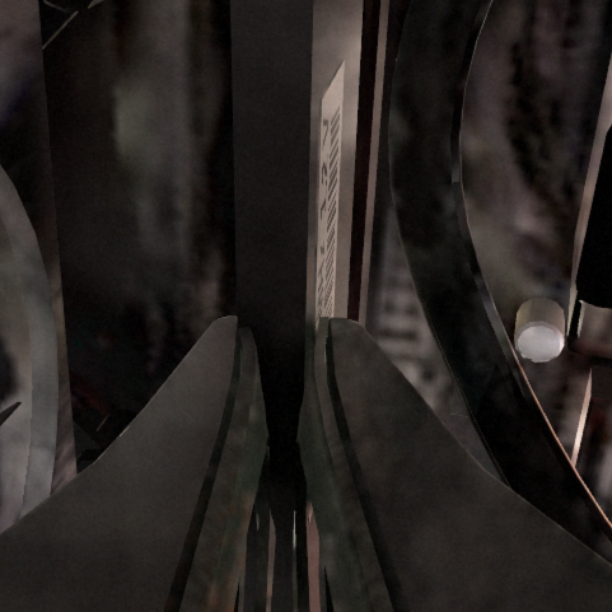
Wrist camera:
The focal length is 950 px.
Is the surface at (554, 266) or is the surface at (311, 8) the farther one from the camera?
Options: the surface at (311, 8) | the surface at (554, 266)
the surface at (554, 266)
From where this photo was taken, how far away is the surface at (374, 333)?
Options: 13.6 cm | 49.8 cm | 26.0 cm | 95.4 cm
13.6 cm
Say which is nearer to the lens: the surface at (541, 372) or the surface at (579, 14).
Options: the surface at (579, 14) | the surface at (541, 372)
the surface at (579, 14)
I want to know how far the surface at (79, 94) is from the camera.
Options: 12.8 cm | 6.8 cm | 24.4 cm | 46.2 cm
12.8 cm
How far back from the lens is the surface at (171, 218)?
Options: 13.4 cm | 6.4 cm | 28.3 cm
13.4 cm
